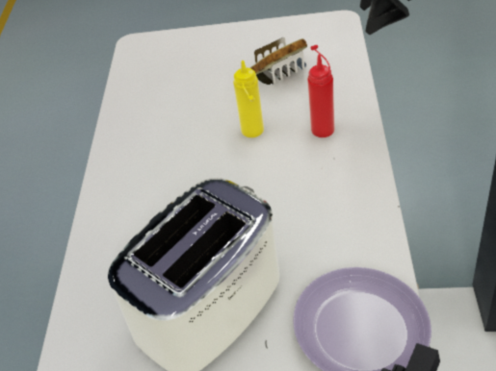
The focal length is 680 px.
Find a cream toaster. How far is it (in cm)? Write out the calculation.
Position in the image: (195, 251)
Endpoints: (132, 339), (268, 203)
Span in pixels = √((268 − 132)² + (339 − 203)²) = 192 px
Real span ≈ 28.7 cm
Depth = focal length × real span / span in pixels = 680 × 28.7 / 192 = 101.6 cm
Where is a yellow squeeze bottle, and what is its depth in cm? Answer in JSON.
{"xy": [254, 117], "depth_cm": 133.8}
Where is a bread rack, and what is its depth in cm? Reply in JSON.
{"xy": [300, 63], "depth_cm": 151.8}
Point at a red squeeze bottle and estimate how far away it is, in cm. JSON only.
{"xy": [326, 116], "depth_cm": 129.8}
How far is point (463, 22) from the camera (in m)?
2.634
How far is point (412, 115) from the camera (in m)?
2.316
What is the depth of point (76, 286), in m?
1.187
